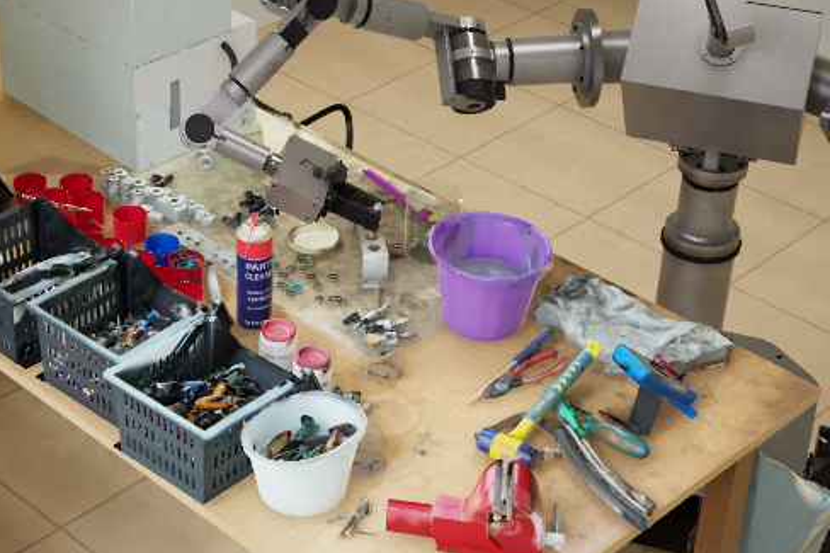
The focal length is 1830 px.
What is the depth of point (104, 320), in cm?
264.1
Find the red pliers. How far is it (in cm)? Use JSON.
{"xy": [499, 390], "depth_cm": 257.1}
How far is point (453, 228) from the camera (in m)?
2.72
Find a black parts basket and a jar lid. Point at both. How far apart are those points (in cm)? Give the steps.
Black parts basket: at (65, 237), depth: about 281.0 cm
Jar lid: at (305, 232), depth: about 292.3 cm
Difference across the image: about 37.0 cm
Depth difference = 292.3 - 281.0 = 11.3 cm
Total distance = sqrt(difference across the image^2 + depth difference^2) = sqrt(37.0^2 + 11.3^2) = 38.7 cm
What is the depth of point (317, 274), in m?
2.83
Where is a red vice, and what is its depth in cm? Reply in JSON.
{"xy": [526, 521], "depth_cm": 225.2}
